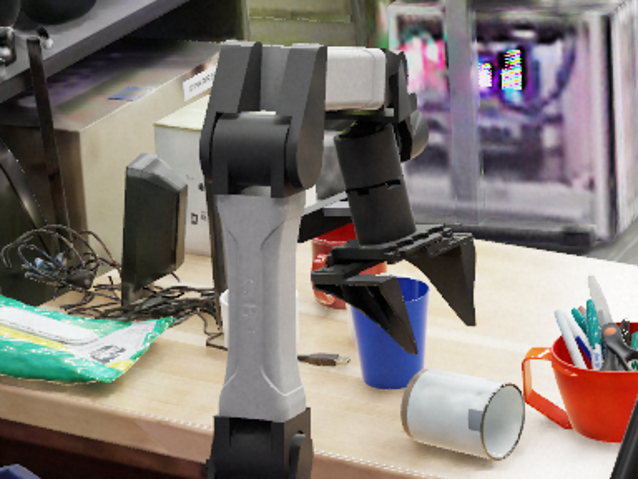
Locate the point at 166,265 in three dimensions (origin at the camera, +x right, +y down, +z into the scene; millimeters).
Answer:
(-163, 28, 3135)

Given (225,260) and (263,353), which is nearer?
(263,353)

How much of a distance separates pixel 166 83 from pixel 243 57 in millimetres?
1522

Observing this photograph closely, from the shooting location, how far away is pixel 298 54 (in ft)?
8.141

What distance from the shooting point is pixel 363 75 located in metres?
2.637

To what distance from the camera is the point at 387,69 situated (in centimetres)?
268.2

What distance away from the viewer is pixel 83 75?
13.349 ft

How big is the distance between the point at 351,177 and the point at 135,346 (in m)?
0.400

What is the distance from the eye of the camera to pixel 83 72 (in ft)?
13.404

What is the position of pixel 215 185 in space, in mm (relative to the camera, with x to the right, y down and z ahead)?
(-88, -46, 2480)

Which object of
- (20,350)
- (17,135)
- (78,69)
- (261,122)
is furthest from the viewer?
(78,69)

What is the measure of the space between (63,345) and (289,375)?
53.7 cm

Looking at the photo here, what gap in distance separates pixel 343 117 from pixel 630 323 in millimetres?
358

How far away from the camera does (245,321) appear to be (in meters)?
2.494

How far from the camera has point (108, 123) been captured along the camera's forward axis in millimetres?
3878

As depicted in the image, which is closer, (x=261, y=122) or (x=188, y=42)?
(x=261, y=122)

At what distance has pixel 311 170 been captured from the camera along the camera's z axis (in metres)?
2.482
